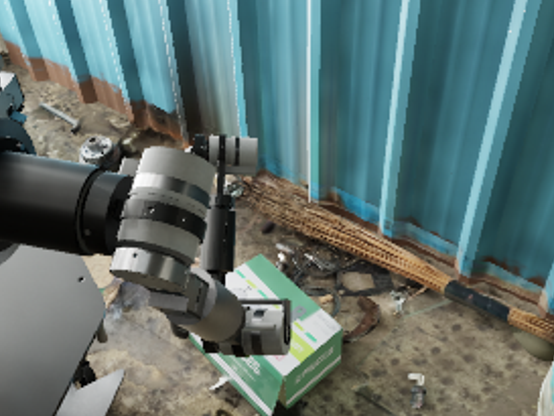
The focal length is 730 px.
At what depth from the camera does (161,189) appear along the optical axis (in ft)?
2.929

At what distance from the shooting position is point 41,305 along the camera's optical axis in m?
1.256

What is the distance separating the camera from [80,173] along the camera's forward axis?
91.5 cm

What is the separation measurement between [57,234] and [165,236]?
0.461 feet

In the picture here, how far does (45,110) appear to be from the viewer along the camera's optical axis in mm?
2175

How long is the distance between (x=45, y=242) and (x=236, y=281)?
651mm

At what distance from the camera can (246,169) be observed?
4.413ft

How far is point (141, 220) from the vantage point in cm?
88.4

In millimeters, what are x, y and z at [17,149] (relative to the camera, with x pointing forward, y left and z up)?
(990, 350, 79)

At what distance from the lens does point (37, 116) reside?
7.071 feet

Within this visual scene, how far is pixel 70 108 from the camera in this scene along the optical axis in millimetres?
2178

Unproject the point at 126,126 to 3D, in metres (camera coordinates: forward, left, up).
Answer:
(2.111, 0.433, 0.233)

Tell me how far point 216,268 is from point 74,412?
37.4cm

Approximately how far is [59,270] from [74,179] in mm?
450

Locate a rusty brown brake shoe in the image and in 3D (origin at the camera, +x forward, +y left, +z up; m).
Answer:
(370, 321), at (1.592, -0.206, -0.251)
